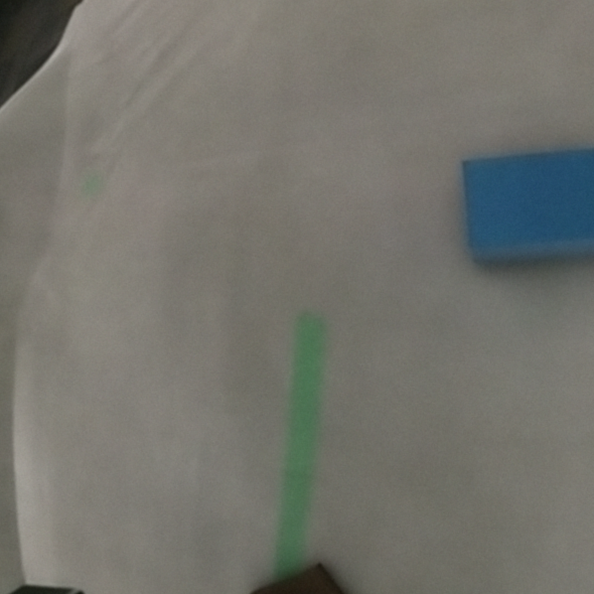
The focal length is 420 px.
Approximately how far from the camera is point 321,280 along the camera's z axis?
0.241m

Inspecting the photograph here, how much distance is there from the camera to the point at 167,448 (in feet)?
0.924

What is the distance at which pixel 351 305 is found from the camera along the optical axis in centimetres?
23.1

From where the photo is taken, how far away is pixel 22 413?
0.386m

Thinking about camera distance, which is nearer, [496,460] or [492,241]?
[492,241]

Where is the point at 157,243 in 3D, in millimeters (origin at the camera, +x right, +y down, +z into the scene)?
(-107, -40, 307)

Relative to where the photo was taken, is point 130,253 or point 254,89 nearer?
point 254,89

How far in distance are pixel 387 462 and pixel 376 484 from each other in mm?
15

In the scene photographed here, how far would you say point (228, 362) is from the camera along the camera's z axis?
0.869 feet

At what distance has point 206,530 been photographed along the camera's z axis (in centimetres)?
25.9

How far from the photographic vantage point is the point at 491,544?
179mm

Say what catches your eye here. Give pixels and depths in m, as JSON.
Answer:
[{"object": "blue block", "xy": [578, 218], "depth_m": 0.145}]

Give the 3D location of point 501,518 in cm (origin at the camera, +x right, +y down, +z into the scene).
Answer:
(10.6, 11.8, 17.9)

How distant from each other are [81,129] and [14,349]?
26.5 cm

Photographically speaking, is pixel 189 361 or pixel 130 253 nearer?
pixel 189 361

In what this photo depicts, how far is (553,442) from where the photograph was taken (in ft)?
0.569

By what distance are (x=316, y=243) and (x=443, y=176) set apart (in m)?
0.083

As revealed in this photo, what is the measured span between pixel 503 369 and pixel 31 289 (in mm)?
447
